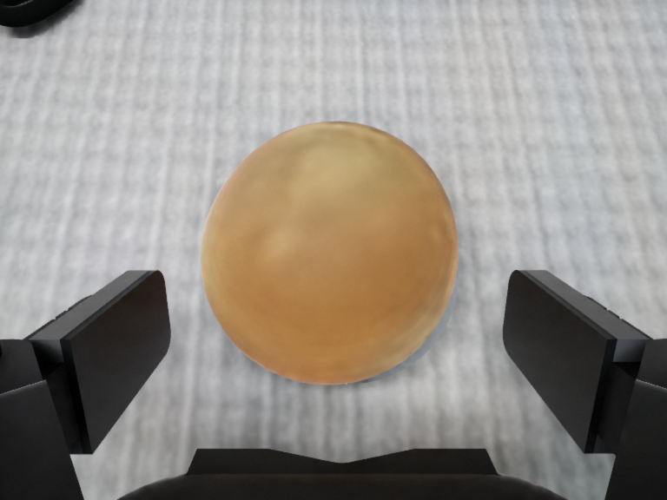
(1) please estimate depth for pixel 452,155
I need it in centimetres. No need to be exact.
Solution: 15 centimetres
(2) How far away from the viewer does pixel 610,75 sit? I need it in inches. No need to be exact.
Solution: 6 inches
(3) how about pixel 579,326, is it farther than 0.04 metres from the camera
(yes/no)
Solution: Yes
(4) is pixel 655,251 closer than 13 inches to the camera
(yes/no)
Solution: Yes
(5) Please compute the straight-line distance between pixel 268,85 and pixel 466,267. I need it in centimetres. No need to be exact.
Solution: 10 centimetres
